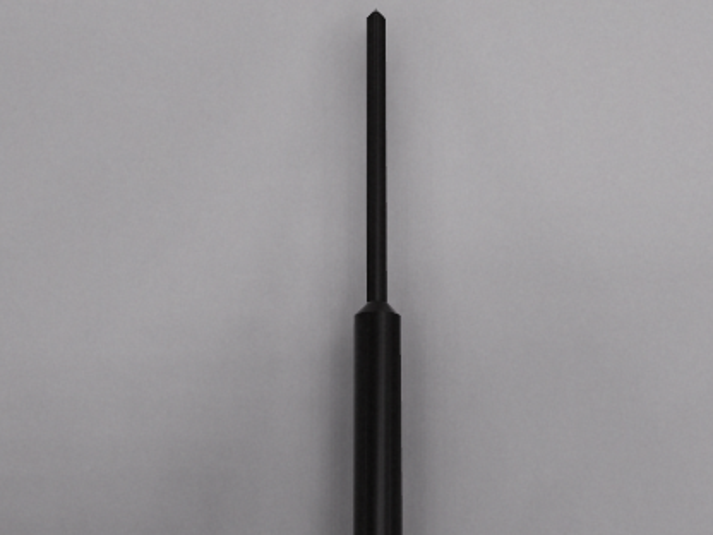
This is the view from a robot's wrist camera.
So how far away from us is the surface at (653,324) in this picture? Measure in cm.
Approx. 12 cm
I need the actual distance from the surface at (653,324) to the surface at (117,206), not the on-screen one. Measure in cm.
Approx. 5 cm
distance camera the surface at (324,525)
Measure in cm.
Approx. 12 cm
Estimate, in the real 3D scene, the distance from the surface at (143,470) to the surface at (376,187). Measure in cm.
Approx. 3 cm
distance camera the surface at (376,187)
Measure in cm.
Approx. 11 cm
Tell me the distance from the camera to the surface at (117,206). Measure in cm.
Approx. 12 cm
distance from camera to the surface at (143,470)? Measure in cm.
Approx. 12 cm
